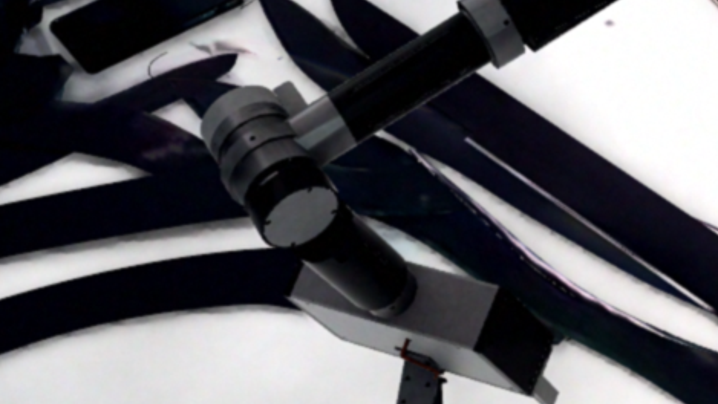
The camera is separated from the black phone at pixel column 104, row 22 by 1.71m.
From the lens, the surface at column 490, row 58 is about 1.09m away.
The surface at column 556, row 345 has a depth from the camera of 1.45m.
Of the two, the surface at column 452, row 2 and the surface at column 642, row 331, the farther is the surface at column 452, row 2.
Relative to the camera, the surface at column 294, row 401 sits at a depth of 1.43m.
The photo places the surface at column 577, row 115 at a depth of 1.62m.
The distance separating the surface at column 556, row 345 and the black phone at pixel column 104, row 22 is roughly 0.54m.
